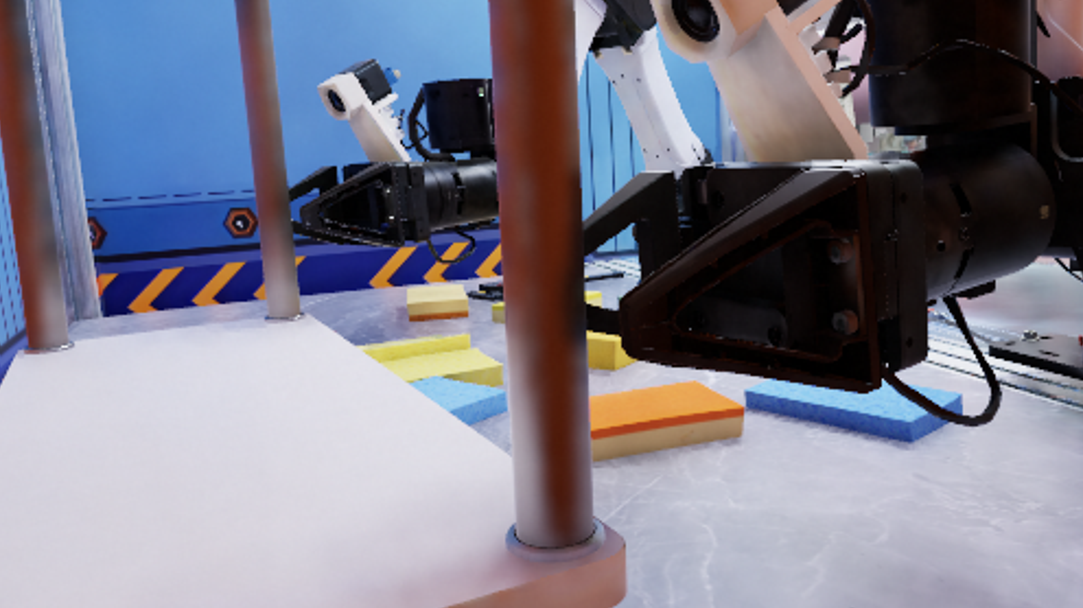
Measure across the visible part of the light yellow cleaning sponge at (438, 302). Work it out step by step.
Real size ≈ 6.8 cm
Opposite edges: (407, 305), (468, 300)
Apparent size = √((468 − 407)² + (305 − 300)²) = 61 px
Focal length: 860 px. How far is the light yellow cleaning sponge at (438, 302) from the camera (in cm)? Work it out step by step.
Distance = focal length × real size / apparent size = 860 × 6.8 / 61 = 95.9 cm
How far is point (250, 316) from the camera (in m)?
1.064
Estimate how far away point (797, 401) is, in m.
0.569
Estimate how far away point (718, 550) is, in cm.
39.5
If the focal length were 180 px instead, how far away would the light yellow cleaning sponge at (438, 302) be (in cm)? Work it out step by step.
Distance = focal length × real size / apparent size = 180 × 6.8 / 61 = 20.1 cm
